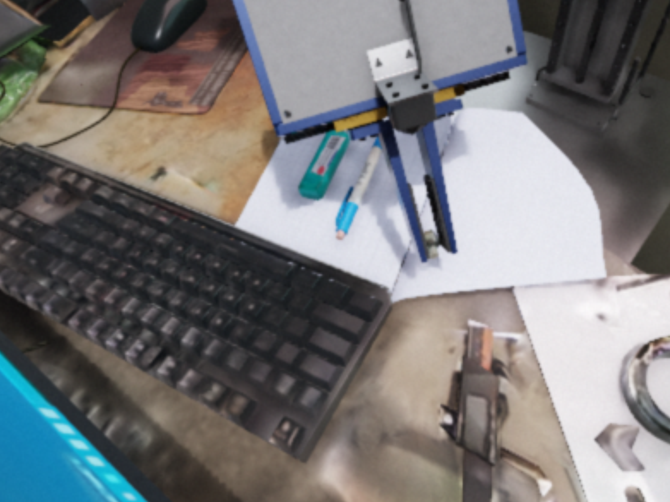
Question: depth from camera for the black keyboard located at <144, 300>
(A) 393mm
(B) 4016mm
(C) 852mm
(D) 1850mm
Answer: (A)

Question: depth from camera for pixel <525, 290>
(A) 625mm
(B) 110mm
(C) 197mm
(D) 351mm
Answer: (D)

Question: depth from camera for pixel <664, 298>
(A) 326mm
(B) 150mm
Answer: (A)

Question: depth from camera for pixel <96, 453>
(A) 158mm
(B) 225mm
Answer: (B)

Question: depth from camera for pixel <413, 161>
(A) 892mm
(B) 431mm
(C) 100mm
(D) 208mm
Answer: (B)

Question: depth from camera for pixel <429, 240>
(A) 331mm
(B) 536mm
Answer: (A)

